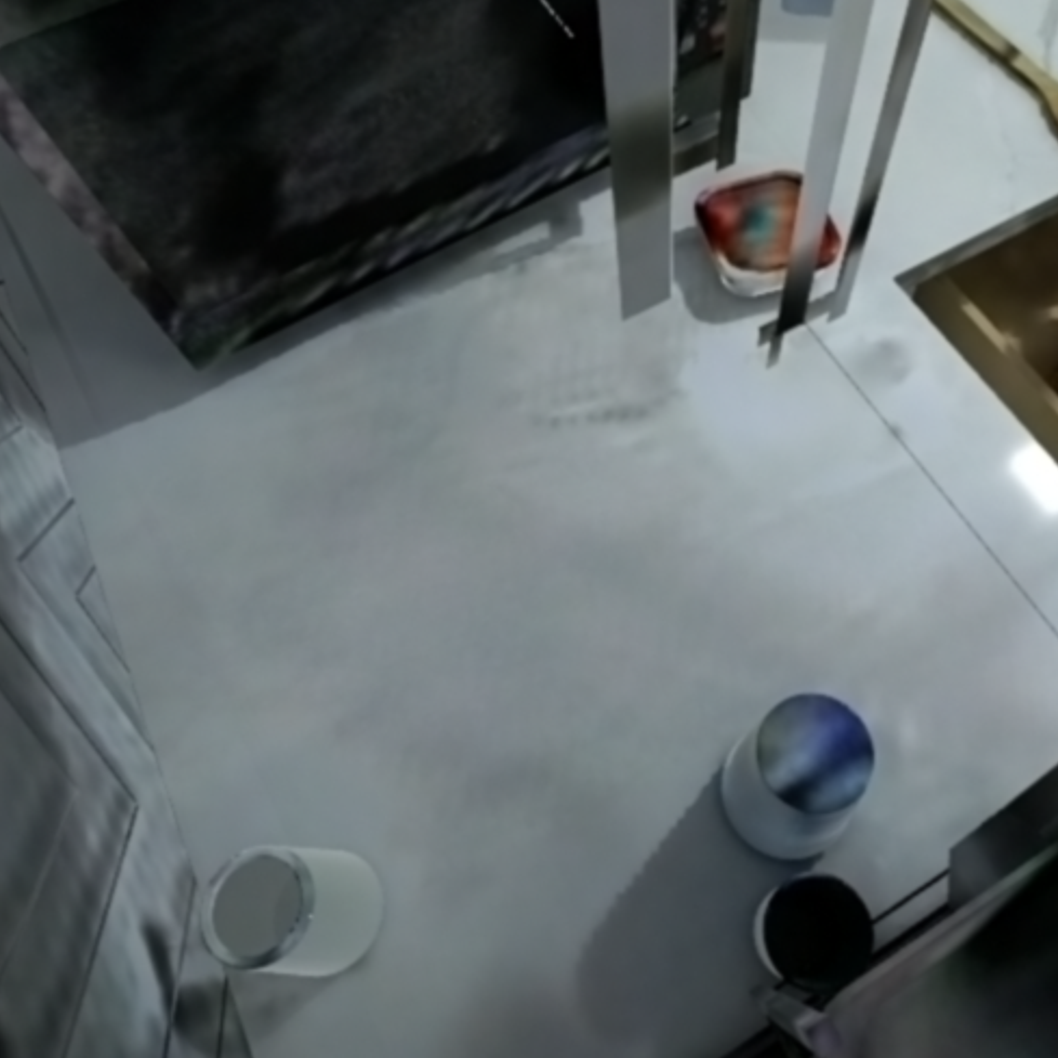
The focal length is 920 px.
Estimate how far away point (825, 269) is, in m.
0.765
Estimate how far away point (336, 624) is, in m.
0.634
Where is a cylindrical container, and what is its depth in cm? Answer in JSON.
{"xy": [769, 799], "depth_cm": 46.4}
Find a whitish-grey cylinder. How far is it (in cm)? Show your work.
Location: (306, 922)
Edges: (286, 973), (296, 848)
Apparent span = sqrt((296 - 286)**2 + (973 - 848)**2) = 125 px
True span ~ 6.3 cm
Depth = focal length * true span / apparent span = 920 * 6.3 / 125 = 46.4 cm
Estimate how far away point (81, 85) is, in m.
0.495
